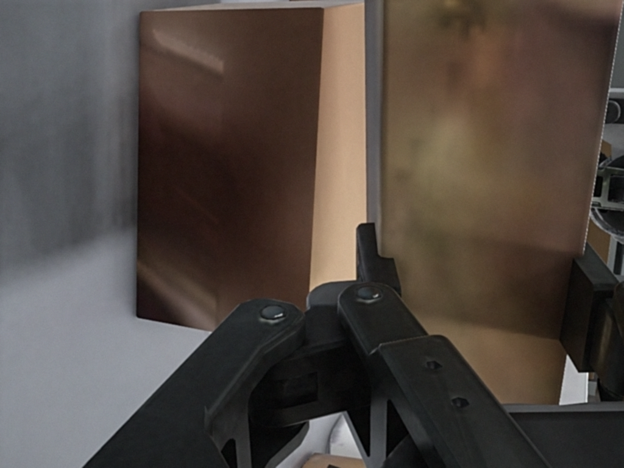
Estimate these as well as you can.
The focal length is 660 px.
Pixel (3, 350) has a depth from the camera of 23 cm.
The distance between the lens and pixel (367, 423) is 12 cm.
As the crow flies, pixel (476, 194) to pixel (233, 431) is 7 cm.
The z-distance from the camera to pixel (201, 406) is 9 cm.
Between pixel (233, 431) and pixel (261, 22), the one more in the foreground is pixel (233, 431).
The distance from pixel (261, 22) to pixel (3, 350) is 15 cm.
